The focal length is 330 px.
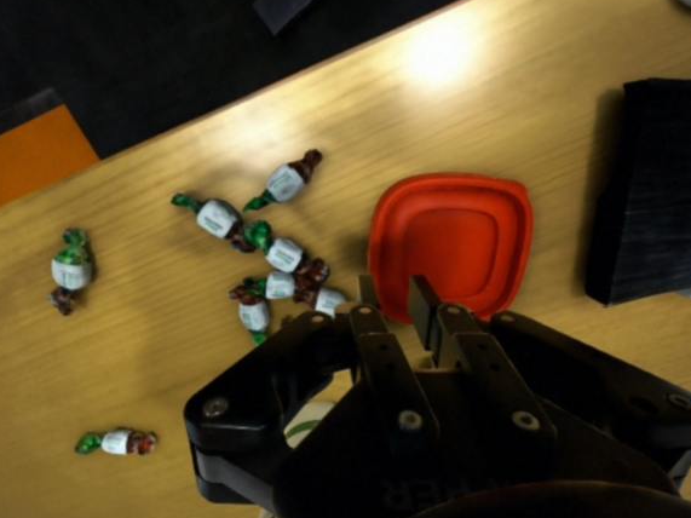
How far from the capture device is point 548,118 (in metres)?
0.210

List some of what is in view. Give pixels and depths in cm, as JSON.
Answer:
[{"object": "candy", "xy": [216, 220], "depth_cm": 21.3}]

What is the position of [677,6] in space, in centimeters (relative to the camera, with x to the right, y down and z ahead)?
(19.4, -14.8, 19.1)

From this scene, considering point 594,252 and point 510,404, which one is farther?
point 594,252

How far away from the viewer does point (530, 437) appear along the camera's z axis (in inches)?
2.70

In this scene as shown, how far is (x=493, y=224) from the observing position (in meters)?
0.228

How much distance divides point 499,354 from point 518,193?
154 millimetres

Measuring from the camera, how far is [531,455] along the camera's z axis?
0.068 metres

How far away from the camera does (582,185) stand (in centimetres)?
22.7

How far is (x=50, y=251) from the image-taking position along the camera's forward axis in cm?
23.1

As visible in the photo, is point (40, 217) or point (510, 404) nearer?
point (510, 404)

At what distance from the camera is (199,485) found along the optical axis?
84mm

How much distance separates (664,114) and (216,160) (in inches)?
10.54

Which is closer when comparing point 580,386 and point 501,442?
point 501,442

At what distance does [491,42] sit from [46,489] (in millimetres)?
529

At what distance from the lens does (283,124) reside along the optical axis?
0.206m

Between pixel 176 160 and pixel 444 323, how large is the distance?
0.640 feet

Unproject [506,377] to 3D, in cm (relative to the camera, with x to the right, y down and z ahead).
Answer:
(4.2, 3.1, 8.6)
